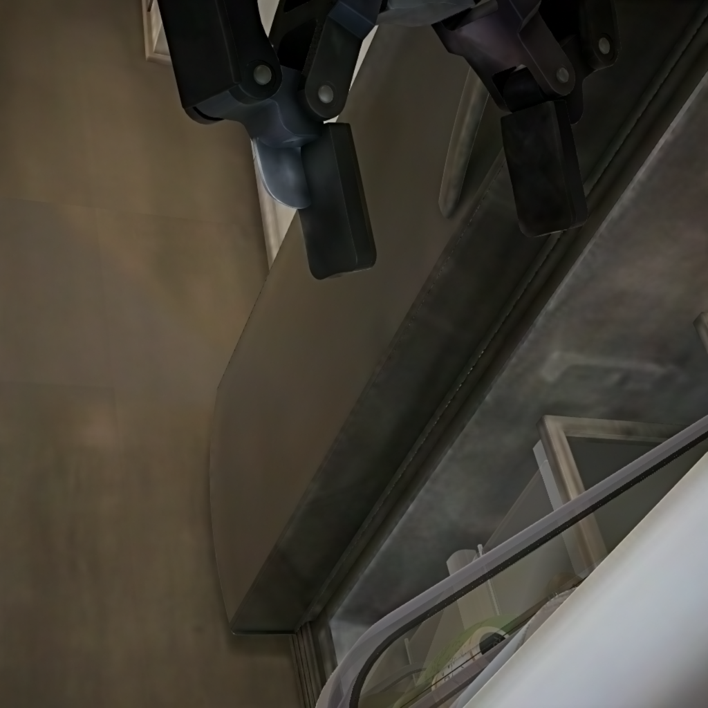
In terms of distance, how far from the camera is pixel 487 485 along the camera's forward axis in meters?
1.358

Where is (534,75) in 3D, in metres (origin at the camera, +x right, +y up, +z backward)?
(0.052, 0.080, -0.354)

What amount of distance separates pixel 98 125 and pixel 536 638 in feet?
6.837

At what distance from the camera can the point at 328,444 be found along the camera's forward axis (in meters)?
1.335

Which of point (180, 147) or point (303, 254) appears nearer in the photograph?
point (303, 254)

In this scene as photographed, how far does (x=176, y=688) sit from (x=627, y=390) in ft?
2.330

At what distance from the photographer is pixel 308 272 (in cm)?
144.0

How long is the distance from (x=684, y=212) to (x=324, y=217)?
80.9 centimetres

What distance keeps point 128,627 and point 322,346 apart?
1.667 feet

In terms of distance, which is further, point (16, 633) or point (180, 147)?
point (180, 147)

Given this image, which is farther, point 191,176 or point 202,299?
point 191,176

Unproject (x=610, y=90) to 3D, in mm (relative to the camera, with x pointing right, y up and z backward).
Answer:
(206, 211, -990)

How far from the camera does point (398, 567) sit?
147.2 centimetres

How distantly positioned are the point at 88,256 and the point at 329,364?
0.787m

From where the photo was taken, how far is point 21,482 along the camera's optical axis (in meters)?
1.684

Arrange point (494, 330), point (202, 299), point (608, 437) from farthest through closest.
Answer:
point (202, 299), point (608, 437), point (494, 330)

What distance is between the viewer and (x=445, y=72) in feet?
3.725

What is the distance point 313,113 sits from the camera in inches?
11.96

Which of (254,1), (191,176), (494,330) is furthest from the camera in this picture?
(191,176)

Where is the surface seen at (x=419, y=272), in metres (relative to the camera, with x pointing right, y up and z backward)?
(0.061, 0.076, -1.159)

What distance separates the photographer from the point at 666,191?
1.042 meters

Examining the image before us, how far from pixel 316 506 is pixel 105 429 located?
0.512m

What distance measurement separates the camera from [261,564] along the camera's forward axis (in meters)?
1.503
